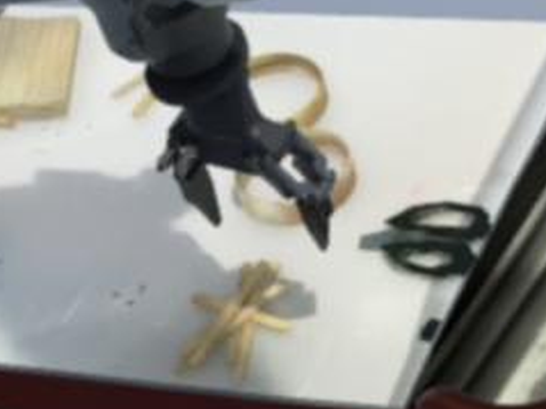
less depth (point [215, 129] vs the wooden panel seen at [23, 74]) ... Point [215, 129]
the yellow tape roll seen at [316, 106] camera range ... 312 centimetres
the black scissors seen at [400, 231] distance from the yellow tape roll seen at [316, 106] ... 17 centimetres
camera range to the black scissors seen at [400, 231] ... 299 centimetres
